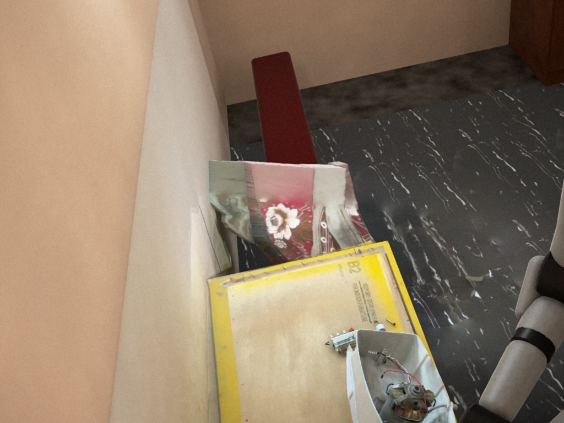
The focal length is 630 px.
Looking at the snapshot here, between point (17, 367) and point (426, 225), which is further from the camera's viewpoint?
point (426, 225)

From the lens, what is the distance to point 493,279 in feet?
6.917

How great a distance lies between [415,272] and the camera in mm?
2195

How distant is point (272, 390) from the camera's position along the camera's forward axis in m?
1.346

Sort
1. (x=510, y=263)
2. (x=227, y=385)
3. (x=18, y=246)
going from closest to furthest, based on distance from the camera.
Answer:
1. (x=18, y=246)
2. (x=227, y=385)
3. (x=510, y=263)

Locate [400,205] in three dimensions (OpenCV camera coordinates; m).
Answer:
(0.463, -0.023, 2.467)

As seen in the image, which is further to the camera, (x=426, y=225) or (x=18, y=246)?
(x=426, y=225)

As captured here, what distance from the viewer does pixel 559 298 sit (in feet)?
3.226

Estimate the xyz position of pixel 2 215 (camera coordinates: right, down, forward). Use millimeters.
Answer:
(-271, 3, 611)

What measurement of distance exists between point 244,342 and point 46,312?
83.4 cm

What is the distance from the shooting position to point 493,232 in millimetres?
2271

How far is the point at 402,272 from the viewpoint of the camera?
220.4 centimetres

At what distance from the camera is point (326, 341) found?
141.7 centimetres

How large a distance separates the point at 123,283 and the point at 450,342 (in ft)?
4.268

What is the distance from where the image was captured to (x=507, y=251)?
2.188m

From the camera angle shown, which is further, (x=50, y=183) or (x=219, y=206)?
(x=219, y=206)

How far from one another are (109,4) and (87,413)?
81.6 cm

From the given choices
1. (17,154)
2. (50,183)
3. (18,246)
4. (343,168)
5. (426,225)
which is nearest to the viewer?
(18,246)

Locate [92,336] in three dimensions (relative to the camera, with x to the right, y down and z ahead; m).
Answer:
(-0.233, 0.155, 0.777)

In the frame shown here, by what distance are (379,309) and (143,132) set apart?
0.663 m

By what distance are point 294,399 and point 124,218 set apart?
56.2cm

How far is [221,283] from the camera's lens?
1612 mm

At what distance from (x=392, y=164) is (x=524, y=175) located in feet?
1.719
